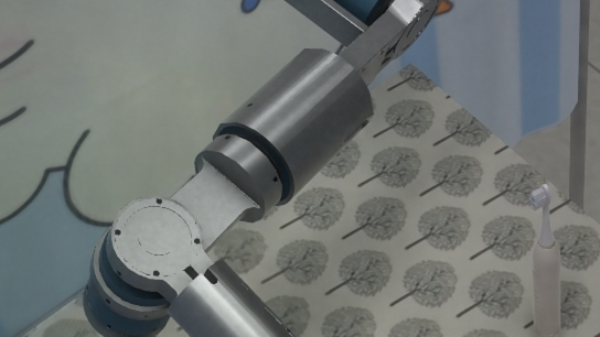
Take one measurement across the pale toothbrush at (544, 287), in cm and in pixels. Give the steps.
Actual size ~ 2.3 cm
Opposite edges: (532, 288), (560, 287)
Apparent size = sqrt((560 - 532)**2 + (288 - 287)**2) = 28 px
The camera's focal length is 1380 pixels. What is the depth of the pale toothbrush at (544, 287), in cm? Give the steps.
Depth = focal length * actual size / apparent size = 1380 * 2.3 / 28 = 113.4 cm
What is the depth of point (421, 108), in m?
1.447
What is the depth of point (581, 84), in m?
1.875
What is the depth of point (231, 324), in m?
0.818
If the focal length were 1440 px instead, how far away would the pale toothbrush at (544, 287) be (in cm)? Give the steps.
Depth = focal length * actual size / apparent size = 1440 * 2.3 / 28 = 118.3 cm
